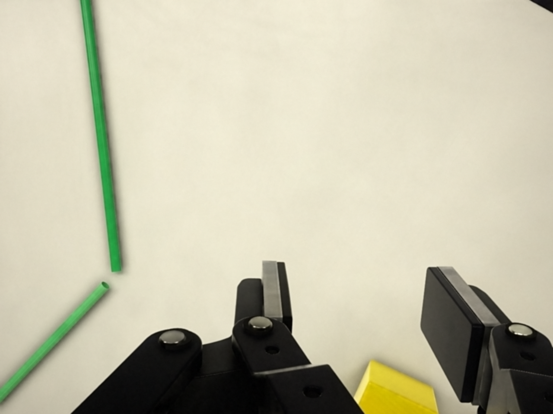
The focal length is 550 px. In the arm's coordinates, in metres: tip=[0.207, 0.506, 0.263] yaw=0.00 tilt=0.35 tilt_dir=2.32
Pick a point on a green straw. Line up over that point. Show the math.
Green straw: at (32, 363)
Going straight down, the gripper lands at: (373, 232)
Error right in the image ~ -0.277 m
Error up in the image ~ -0.125 m
Image right, in the arm's axes = (cos(yaw), sin(yaw)) = (cos(0.00), sin(0.00)) = (1.000, 0.000)
Image up, in the arm's axes = (-sin(yaw), cos(yaw)) = (0.000, 1.000)
Move = error right * image right + error up * image up = -0.277 * (1.000, 0.000) + (-0.125) * (0.000, 1.000) = (-0.277, -0.125) m
New position = tip + move = (0.207, 0.506) + (-0.277, -0.125) = (-0.070, 0.381) m
Distance to move = sqrt((-0.277)**2 + (-0.125)**2) = 0.304 m
Already lined up (within 0.02 m)? 0.304 >= 0.02, so no
